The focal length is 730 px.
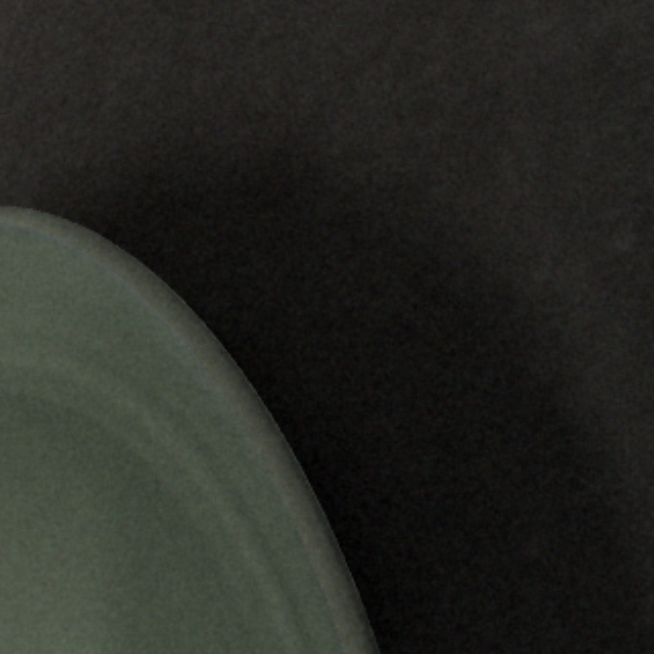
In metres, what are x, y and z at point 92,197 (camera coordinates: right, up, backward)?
(-0.050, 0.029, -0.153)

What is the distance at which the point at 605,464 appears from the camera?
8.8 cm

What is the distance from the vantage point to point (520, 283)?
0.329 ft

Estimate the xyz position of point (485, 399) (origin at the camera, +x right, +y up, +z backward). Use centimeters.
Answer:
(2.2, -1.0, -9.8)

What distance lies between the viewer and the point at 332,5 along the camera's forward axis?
133 millimetres

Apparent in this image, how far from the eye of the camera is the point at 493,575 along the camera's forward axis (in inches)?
3.58

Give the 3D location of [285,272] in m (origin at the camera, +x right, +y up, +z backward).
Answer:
(-0.007, 0.009, -0.121)

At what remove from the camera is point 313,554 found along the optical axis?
0.209 feet

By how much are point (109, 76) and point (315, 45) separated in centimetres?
5.9

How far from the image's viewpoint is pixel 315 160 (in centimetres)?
12.4

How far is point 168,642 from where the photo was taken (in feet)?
0.316

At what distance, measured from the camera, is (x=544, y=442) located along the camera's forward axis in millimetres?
93

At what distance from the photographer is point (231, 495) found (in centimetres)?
9.4
